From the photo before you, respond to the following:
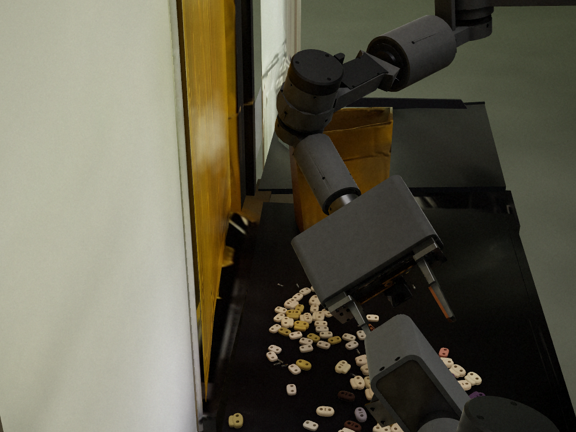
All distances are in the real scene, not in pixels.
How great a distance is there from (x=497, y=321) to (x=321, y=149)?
0.349 meters

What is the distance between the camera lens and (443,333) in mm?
1096

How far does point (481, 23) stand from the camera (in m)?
1.132

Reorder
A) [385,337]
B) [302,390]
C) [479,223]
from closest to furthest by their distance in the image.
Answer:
1. [385,337]
2. [302,390]
3. [479,223]

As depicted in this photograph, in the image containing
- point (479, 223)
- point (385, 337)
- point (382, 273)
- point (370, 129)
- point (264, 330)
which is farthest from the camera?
point (479, 223)

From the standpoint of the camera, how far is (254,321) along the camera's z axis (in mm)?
1118

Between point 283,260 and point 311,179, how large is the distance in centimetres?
30.8

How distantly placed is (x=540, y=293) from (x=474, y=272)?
134.3cm

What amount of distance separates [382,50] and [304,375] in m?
0.402

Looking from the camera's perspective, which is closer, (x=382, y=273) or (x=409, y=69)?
(x=382, y=273)

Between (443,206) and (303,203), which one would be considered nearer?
(303,203)

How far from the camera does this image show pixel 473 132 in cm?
164.8

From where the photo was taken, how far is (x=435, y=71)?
1.098 meters

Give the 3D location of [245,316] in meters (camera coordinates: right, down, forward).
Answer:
(-0.055, 0.130, 1.127)

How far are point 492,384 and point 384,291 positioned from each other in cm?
20.3

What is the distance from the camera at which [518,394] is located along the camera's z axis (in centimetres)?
99.5

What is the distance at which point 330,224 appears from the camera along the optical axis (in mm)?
917

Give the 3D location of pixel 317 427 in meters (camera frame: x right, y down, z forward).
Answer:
(0.032, 0.229, 0.944)

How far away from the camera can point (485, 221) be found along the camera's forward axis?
1.343 m

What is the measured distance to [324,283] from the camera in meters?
0.891

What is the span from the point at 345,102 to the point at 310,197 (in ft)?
0.869

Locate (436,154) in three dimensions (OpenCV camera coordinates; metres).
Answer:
(0.267, -0.110, 1.563)
